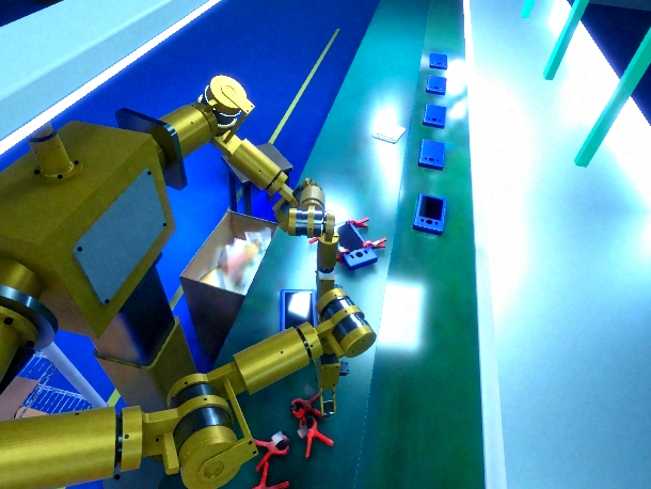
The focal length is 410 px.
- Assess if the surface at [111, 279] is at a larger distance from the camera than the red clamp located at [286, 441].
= No
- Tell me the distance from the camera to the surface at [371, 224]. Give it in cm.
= 152.0
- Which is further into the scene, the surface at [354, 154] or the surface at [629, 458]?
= surface at [354, 154]
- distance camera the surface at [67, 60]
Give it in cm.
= 31.3
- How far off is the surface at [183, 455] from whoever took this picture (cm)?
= 50.5
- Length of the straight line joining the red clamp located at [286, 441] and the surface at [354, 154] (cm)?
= 124.4
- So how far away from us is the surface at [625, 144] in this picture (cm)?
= 102.6
